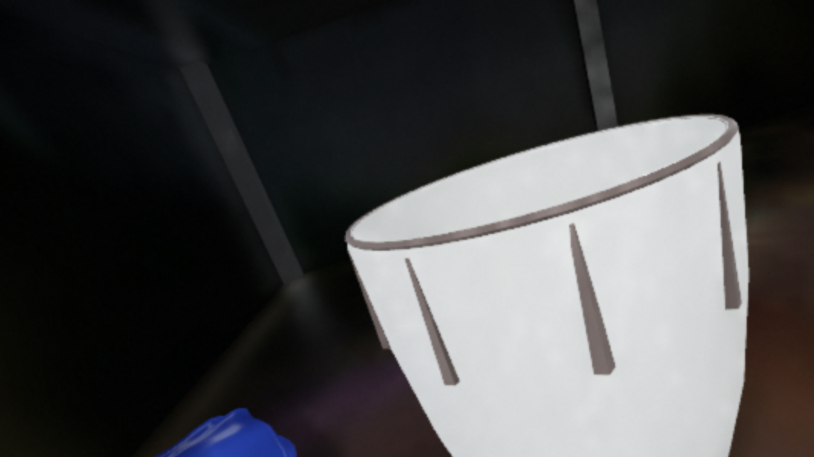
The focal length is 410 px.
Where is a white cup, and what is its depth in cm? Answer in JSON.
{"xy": [600, 298], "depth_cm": 5.6}
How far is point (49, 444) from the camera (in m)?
0.162
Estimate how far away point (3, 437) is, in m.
0.148
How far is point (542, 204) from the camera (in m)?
0.126
